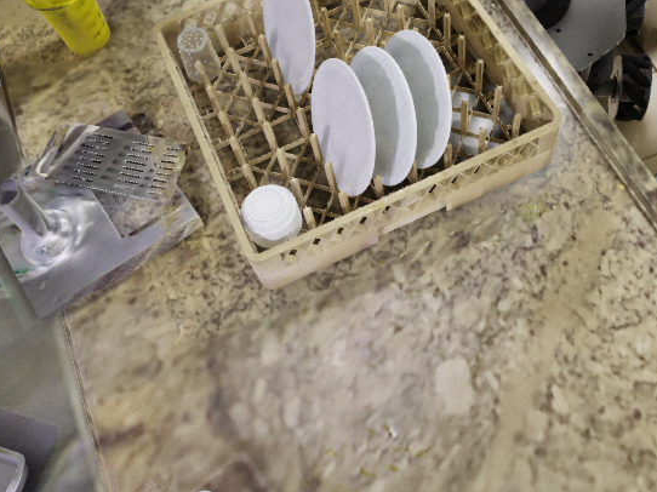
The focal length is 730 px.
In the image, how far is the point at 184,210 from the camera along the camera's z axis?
115.8 cm

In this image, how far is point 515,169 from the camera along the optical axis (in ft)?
3.611

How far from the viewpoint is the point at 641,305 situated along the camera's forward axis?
1024mm

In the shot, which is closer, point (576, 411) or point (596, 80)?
point (576, 411)

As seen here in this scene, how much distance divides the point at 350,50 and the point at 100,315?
610 mm

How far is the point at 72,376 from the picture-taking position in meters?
1.082

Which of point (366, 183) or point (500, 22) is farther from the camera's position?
point (500, 22)

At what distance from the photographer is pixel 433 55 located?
100.6 centimetres

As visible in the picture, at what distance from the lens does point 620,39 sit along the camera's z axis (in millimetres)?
1853

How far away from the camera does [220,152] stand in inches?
48.72

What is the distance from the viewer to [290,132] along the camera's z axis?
1.234 meters

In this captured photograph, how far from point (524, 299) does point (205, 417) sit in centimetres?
48.5

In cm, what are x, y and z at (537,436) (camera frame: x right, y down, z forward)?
(27.7, 25.3, 96.8)

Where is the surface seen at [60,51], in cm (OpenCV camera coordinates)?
(-50.4, -36.6, 138.8)

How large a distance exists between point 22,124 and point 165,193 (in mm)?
355

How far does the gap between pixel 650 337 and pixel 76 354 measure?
0.830m

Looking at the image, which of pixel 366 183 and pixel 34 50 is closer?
pixel 366 183
